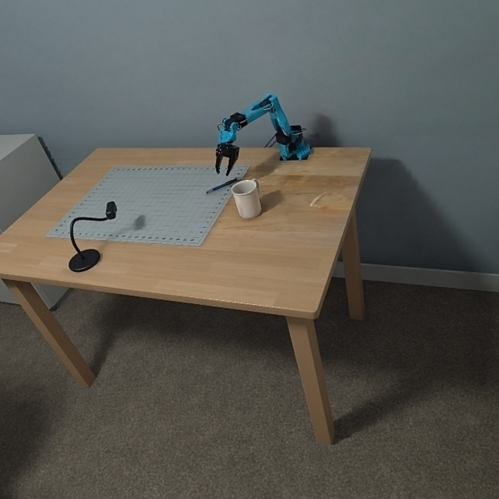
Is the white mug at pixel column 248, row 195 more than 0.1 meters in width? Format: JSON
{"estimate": false}
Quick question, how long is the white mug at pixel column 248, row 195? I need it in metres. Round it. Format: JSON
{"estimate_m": 0.1}
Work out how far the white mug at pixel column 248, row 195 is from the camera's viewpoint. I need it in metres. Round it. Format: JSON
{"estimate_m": 1.4}
